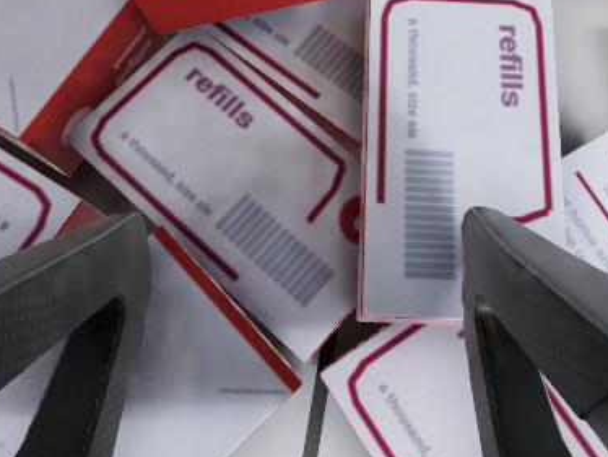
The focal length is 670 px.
end effector advance needed to reach the surface at (x=496, y=135) = 2 cm
L/R of the surface at (x=496, y=135) w.r.t. gripper = right
